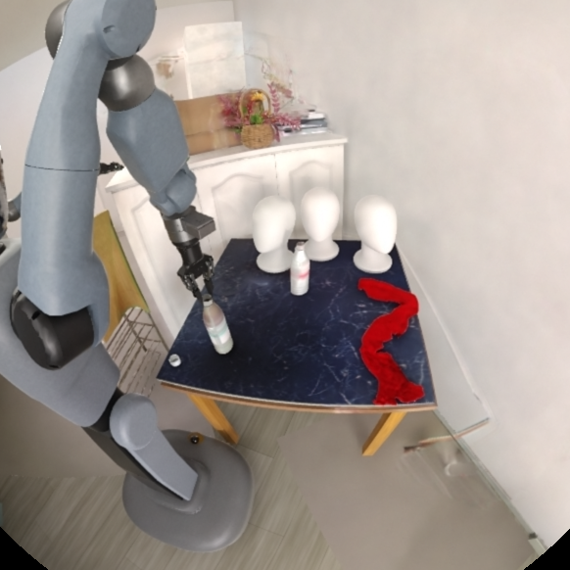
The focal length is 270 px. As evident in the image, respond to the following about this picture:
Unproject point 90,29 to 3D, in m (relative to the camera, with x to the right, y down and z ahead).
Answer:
(-0.170, -0.210, 0.111)

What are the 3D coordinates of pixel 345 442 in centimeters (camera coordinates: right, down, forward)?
(29.9, 80.2, 119.6)

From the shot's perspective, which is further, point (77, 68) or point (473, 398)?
point (473, 398)

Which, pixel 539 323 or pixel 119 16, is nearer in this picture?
pixel 119 16

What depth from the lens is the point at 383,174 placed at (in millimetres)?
1094

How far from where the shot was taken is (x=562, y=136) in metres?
0.335

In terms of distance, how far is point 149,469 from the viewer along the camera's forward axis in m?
0.559

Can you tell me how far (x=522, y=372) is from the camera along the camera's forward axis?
0.665m

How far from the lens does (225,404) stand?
4.619ft

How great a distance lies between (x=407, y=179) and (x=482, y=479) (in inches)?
59.74

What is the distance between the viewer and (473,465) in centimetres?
93.9

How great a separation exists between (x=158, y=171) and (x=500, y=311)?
104.4cm

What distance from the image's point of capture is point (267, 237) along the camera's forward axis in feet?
3.188

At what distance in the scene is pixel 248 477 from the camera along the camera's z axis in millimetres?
917

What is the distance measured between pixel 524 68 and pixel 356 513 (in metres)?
1.715

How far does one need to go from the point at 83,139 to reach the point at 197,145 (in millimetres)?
1123

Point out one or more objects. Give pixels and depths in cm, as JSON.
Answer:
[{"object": "white plastic bottle", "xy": [303, 260], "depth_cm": 88.4}, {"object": "water bottle", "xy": [210, 308], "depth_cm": 67.6}, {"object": "bright red scarf", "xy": [379, 334], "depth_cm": 78.5}, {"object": "artificial flowers", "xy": [257, 120], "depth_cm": 104.8}]

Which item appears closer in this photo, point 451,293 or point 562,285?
point 562,285
